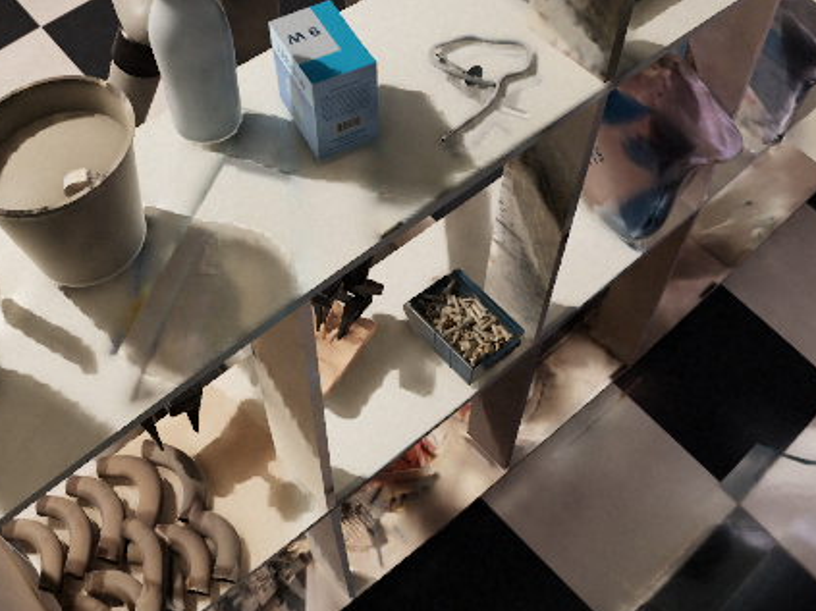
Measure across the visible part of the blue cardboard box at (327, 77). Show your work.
Actual size ≈ 15.0 cm
Edges: (302, 9), (354, 148)
Size in pixels = sqrt((354 - 302)^2 + (148 - 9)^2) = 148 px
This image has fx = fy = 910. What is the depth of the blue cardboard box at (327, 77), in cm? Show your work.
Depth = focal length * actual size / size in pixels = 910 * 15.0 / 148 = 92.2 cm
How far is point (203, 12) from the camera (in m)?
0.769
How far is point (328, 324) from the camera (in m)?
1.390
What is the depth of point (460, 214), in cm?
157.3
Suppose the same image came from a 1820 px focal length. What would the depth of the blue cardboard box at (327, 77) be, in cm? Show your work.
Depth = focal length * actual size / size in pixels = 1820 * 15.0 / 148 = 184.5 cm
